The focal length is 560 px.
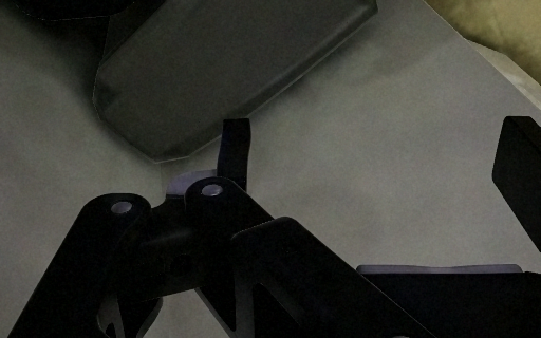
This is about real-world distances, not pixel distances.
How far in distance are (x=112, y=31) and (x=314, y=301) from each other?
3.090 ft

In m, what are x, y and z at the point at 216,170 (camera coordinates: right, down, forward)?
(-0.013, 0.000, 0.137)

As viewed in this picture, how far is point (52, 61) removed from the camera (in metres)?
0.873

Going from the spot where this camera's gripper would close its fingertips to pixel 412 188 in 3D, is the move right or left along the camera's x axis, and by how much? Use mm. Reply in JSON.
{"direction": "right", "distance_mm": 140}

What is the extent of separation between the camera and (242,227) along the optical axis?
0.105 metres

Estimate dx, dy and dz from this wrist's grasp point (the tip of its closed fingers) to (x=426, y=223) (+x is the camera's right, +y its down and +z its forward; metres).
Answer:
(0.145, 0.071, 0.454)

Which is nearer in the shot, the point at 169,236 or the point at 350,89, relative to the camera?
the point at 169,236

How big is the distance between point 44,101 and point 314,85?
415 mm

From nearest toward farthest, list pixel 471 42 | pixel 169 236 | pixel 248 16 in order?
1. pixel 169 236
2. pixel 248 16
3. pixel 471 42

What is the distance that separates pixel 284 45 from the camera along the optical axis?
33.58 inches

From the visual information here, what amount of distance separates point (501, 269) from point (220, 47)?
2.525 feet

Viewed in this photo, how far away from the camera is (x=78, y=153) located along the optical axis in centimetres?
78.9

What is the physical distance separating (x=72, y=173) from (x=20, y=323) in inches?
27.48

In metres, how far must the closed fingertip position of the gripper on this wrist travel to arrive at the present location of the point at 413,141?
0.566

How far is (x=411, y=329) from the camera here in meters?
0.078

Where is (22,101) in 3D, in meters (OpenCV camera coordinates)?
(-0.327, -0.089, 0.734)

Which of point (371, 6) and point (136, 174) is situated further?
point (136, 174)

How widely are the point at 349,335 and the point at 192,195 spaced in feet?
0.165

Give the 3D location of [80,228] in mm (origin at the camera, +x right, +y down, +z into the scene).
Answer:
(-36, 11, 107)

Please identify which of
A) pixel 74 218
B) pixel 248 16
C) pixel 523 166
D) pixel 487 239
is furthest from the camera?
pixel 248 16

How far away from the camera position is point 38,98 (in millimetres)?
774

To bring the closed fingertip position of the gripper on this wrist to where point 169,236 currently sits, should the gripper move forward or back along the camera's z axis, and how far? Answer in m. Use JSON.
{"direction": "back", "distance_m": 0.057}

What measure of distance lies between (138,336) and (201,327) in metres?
0.624

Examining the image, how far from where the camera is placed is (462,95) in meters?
0.718

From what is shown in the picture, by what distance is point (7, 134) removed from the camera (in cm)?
66.6

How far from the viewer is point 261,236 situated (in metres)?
0.096

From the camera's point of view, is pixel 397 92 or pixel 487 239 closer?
pixel 487 239
